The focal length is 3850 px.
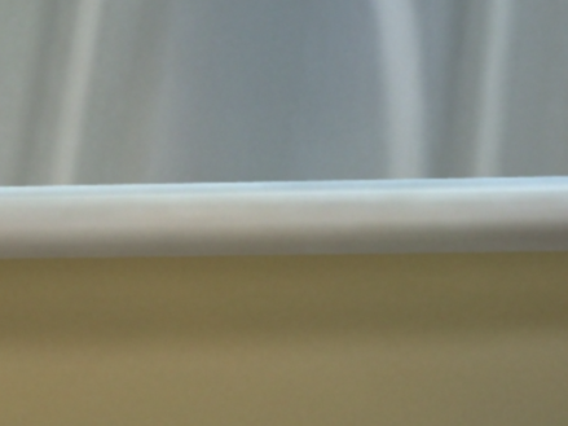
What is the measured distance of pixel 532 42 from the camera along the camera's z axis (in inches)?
22.65

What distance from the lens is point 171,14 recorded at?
23.42 inches

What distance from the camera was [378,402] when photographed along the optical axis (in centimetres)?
44.3

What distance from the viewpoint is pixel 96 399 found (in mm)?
452

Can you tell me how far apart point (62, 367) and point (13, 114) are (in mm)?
146

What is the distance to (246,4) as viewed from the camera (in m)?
0.59

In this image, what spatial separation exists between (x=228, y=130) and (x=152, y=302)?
0.14 meters

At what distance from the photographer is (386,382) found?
0.44m

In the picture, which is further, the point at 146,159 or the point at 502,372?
the point at 146,159

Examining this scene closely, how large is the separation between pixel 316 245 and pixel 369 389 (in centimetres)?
2.3

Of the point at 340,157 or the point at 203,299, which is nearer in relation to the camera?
the point at 203,299

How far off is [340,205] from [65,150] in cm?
16.7

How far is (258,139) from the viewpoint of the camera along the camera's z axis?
579mm

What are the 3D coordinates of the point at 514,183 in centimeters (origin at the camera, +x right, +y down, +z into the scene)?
(2.5, -0.3, 42.6)

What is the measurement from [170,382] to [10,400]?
2.0 centimetres

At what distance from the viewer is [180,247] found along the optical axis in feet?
1.42

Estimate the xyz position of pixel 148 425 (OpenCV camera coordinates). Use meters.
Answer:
(-0.016, 0.025, 0.451)

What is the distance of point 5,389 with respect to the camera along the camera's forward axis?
0.45m

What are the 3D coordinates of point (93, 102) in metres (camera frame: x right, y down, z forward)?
(-0.029, -0.017, 0.592)

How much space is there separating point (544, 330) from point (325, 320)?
0.03m

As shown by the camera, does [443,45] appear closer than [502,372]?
No
